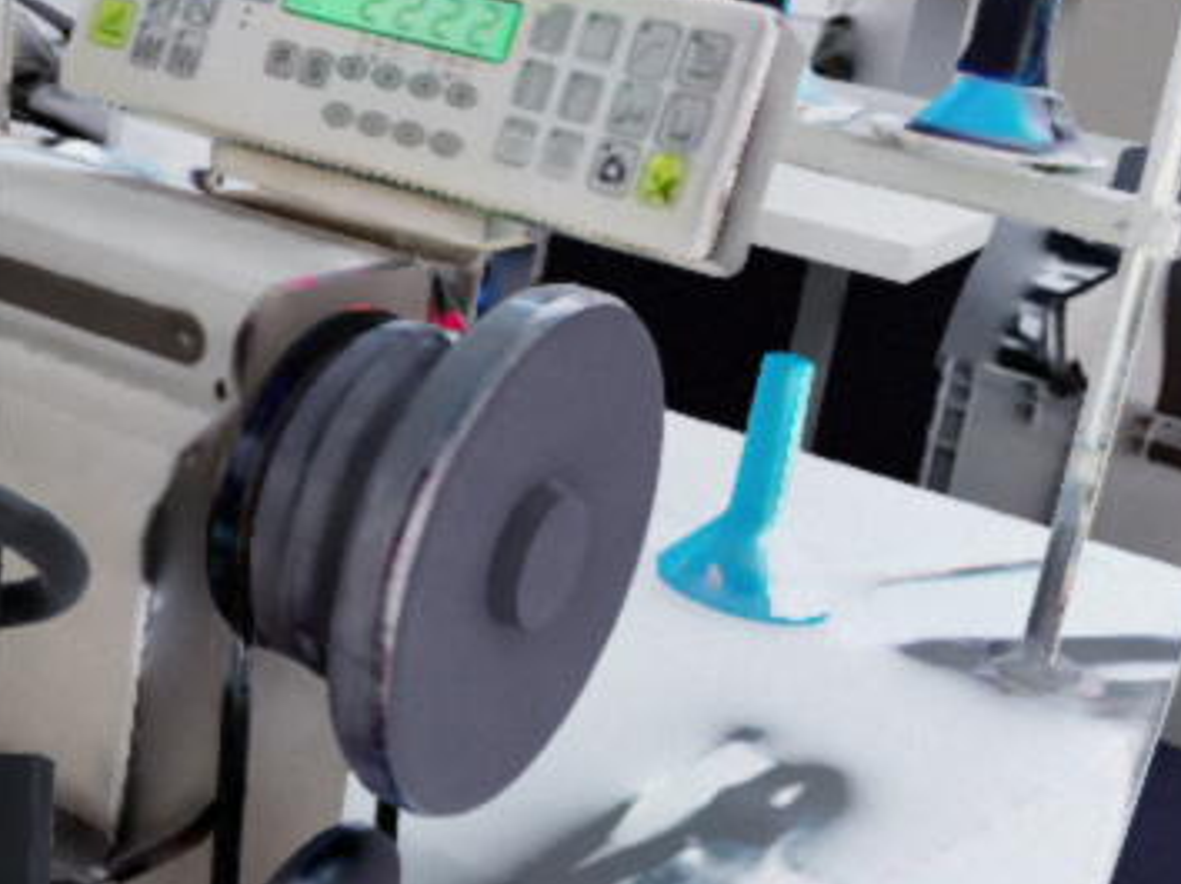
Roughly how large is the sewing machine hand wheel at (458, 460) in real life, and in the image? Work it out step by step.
Physical size ≈ 11.2 cm
Edge pixels: (330, 717), (545, 287)
Size in the image = √((545 − 330)² + (717 − 287)²) = 481 px
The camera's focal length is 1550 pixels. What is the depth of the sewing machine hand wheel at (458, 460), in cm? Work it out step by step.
Distance from the camera = focal length × physical size / size in the image = 1550 × 11.2 / 481 = 36.1 cm
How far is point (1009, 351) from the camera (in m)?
1.79
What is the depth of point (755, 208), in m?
0.42
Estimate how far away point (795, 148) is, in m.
0.82
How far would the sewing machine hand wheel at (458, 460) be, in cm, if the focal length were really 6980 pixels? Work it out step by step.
Distance from the camera = focal length × physical size / size in the image = 6980 × 11.2 / 481 = 162.5 cm
